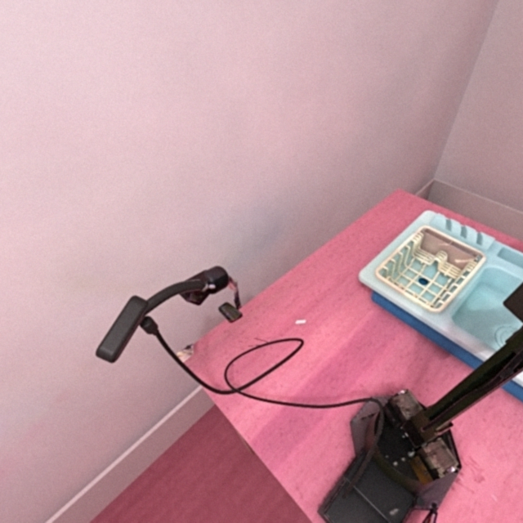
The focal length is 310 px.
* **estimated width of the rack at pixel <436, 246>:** 146 millimetres
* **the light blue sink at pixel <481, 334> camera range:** 601 millimetres
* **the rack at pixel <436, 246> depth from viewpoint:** 689 millimetres
